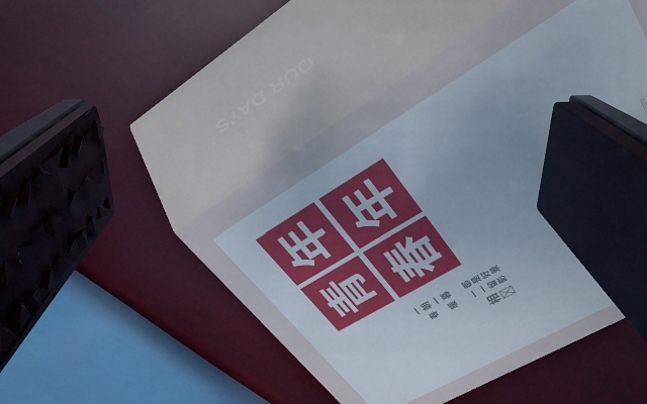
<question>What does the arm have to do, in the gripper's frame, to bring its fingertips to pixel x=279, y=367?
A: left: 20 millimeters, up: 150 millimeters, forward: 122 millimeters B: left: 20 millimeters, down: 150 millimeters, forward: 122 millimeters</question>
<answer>B</answer>
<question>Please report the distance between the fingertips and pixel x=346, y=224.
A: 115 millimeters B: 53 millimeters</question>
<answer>A</answer>
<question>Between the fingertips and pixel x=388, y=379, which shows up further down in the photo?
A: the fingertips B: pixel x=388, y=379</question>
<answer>B</answer>
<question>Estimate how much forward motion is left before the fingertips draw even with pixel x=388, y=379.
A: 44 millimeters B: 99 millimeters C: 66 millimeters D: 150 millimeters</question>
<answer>B</answer>
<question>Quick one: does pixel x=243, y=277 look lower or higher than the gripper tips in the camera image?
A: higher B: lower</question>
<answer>B</answer>
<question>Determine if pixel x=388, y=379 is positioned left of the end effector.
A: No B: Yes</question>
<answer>A</answer>
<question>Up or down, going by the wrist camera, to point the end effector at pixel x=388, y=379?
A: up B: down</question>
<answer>B</answer>
